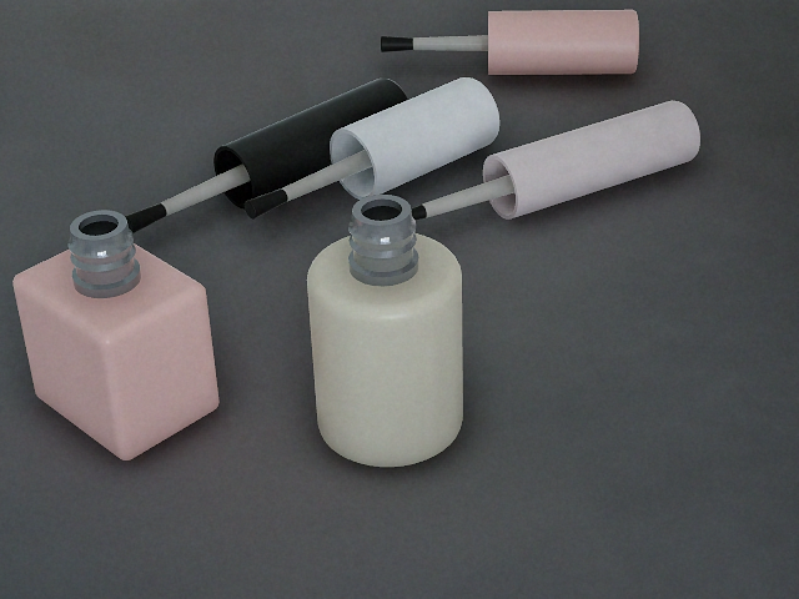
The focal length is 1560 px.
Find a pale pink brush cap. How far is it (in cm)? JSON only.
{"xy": [592, 160], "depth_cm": 37.4}
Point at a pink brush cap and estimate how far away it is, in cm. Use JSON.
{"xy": [582, 38], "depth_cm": 42.5}
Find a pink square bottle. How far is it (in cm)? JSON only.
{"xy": [127, 387], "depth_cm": 29.6}
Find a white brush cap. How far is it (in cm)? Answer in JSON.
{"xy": [375, 147], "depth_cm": 37.3}
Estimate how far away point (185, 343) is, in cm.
30.3
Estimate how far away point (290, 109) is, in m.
0.426
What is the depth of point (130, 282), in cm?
29.9
